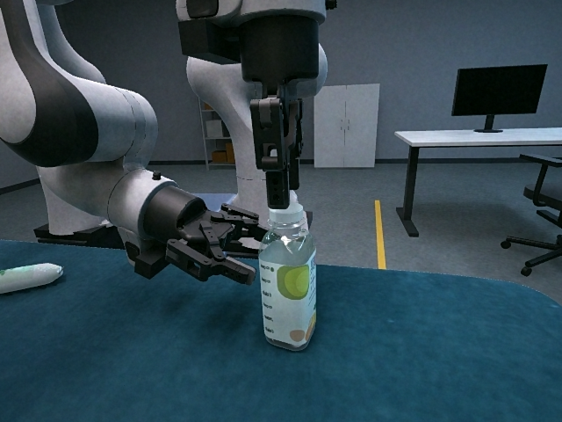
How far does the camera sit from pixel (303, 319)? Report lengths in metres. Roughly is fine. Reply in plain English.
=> I'd estimate 0.36m.
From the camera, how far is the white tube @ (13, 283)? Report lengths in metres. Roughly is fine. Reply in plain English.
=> It's 0.51m away.
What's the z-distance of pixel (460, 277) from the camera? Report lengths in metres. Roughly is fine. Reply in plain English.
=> Its depth is about 0.51m.
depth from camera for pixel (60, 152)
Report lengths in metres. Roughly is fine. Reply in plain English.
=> Pixel (60, 152) sits about 0.30m away.
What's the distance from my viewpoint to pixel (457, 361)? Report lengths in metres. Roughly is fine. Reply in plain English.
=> It's 0.35m away.
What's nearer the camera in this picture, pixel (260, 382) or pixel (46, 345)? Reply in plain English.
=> Pixel (260, 382) is closest.
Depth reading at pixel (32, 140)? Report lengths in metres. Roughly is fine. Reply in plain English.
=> Roughly 0.29m from the viewpoint.
